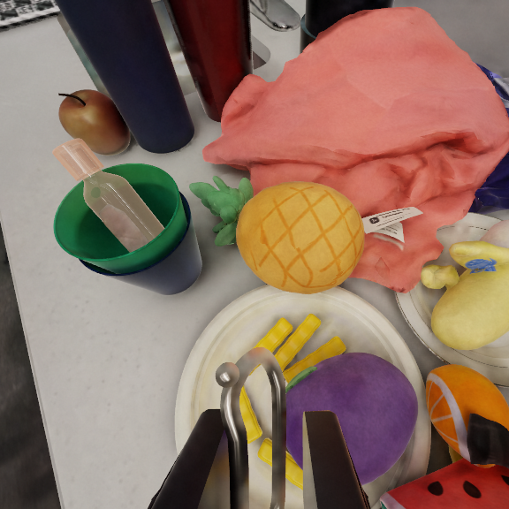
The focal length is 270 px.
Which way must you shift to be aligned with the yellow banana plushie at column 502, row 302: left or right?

Right

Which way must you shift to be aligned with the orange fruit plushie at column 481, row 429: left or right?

Right

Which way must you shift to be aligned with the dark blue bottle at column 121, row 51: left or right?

Left

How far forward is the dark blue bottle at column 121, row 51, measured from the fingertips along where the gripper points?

16.8 cm

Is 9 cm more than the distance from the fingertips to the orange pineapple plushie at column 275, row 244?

No

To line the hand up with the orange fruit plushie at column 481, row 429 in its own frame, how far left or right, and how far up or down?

11.2 cm right, 4.9 cm down

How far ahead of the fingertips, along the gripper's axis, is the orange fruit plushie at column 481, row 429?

9.5 cm

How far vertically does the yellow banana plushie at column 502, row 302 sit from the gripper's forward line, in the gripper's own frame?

1.6 cm up

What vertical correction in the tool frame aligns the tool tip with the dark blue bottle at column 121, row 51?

22.7 cm up

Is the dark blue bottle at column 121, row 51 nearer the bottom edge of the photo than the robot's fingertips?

No

